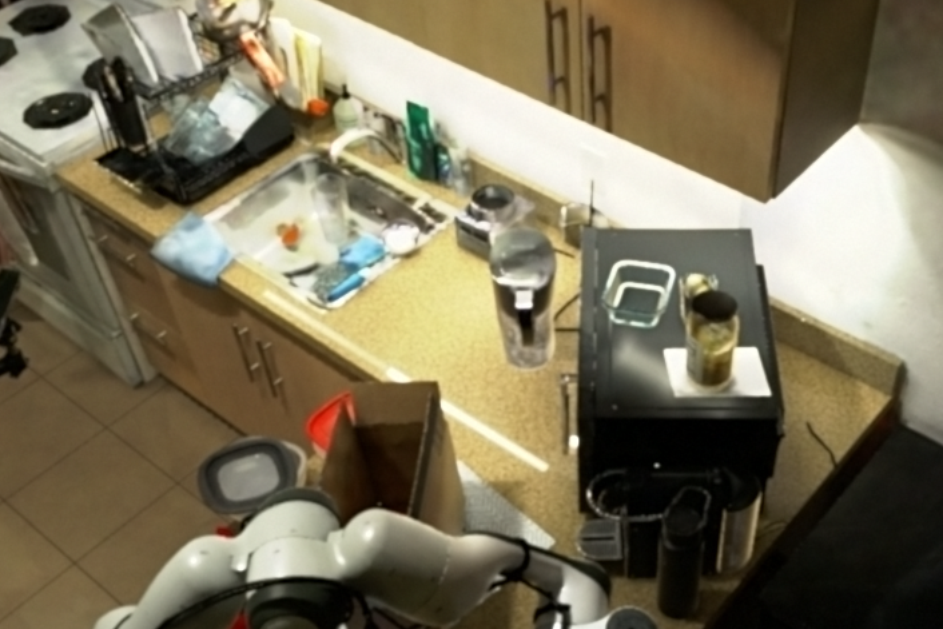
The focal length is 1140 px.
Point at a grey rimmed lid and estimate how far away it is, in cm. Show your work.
Pixel: (243, 466)
Edges: (199, 492), (295, 460)
Apparent span = √((295 − 199)² + (492 − 460)²) = 101 px
Real span ≈ 18.2 cm
Distance from the camera = focal length × real span ÷ apparent span = 1140 × 18.2 ÷ 101 = 205.4 cm
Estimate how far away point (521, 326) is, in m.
2.252
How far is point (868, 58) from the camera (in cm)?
196.1
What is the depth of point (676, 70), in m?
1.850
